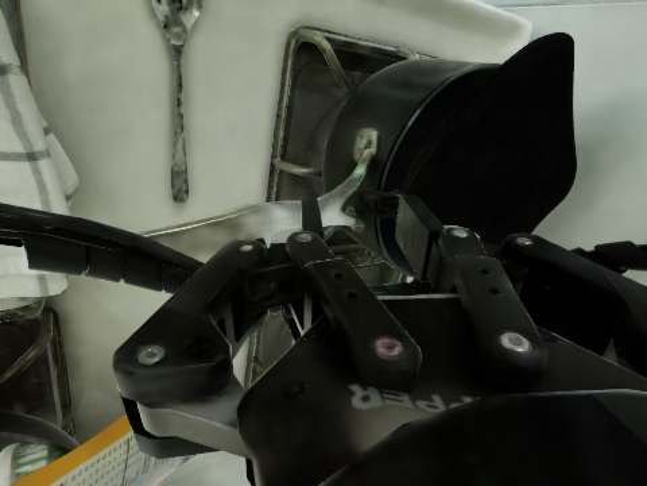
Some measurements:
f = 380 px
The silver spoon seen at (188,11) lies at a distance from the point at (440,157) of about 19.6 cm.
The picture puts the silver spoon seen at (188,11) at a depth of 24.7 cm.
The range offset of the grate seen at (46,327) beyond the point at (523,369) is 19.4 cm.
The depth of the point at (200,251) is 16.9 cm.
